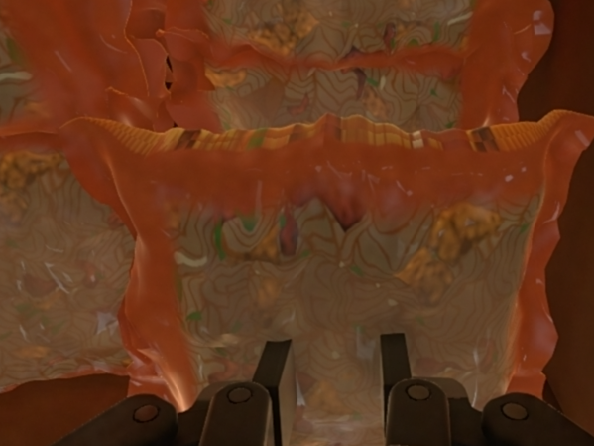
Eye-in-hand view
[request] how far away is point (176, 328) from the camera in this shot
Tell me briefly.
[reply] I'd say 153 mm.
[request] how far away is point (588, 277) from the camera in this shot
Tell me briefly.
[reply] I'd say 189 mm.
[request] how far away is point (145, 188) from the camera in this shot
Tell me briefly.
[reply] I'd say 135 mm.
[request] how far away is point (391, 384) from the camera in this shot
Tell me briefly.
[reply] I'd say 122 mm.
